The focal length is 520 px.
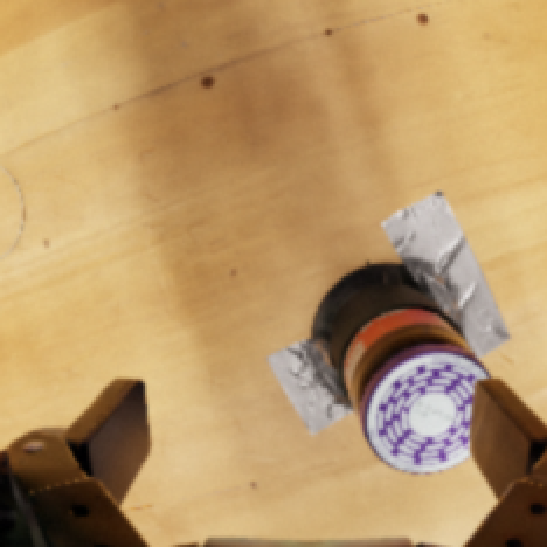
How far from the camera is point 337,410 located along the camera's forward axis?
375 mm

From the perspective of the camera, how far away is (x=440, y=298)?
1.154ft

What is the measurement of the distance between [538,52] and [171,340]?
344mm

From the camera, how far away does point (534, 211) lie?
1.132 ft

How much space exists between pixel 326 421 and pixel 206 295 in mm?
128

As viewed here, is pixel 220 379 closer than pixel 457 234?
No

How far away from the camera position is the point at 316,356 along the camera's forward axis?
1.194 feet

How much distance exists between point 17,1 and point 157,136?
6.64 inches

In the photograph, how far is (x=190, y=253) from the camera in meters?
0.362

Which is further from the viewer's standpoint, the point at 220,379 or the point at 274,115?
the point at 220,379

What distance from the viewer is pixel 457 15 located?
1.066 ft

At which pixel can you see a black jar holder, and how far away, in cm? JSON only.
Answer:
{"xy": [368, 298], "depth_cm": 32.8}

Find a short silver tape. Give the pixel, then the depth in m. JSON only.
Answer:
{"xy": [326, 403], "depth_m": 0.375}

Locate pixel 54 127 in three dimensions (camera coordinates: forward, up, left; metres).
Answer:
(0.352, 0.105, 0.163)

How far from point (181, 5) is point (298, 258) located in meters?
0.199

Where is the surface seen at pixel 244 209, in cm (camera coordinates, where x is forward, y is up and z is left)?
(35.5, 4.4, 2.0)

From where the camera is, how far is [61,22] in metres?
0.339

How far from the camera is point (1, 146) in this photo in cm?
35.6
